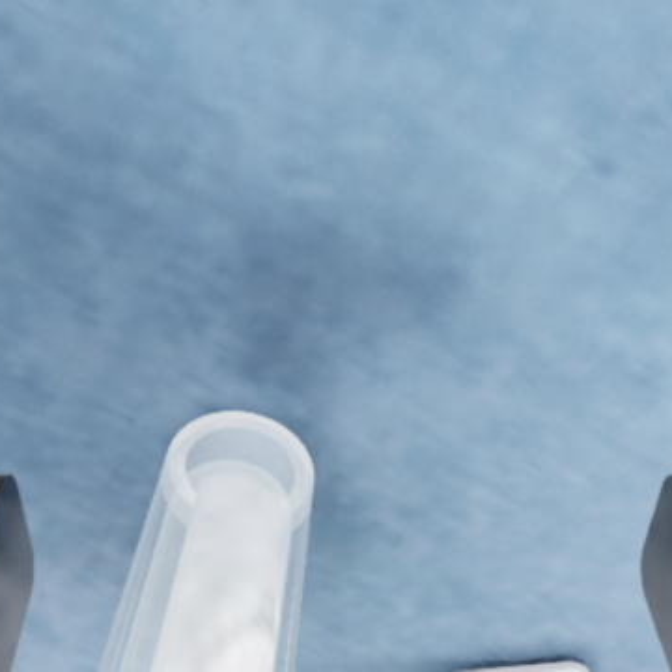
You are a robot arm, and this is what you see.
Would moving the gripper 9 centimeters in its pointing direction leave it still before the clear jar at (219,564)? (Y/N)
=> Y
Measure the gap from the fingertips to pixel (585,671).
=> 35.3 centimeters
Must the jaws be moved left so they line up with the clear jar at (219,564)? (Y/N)
=> Y
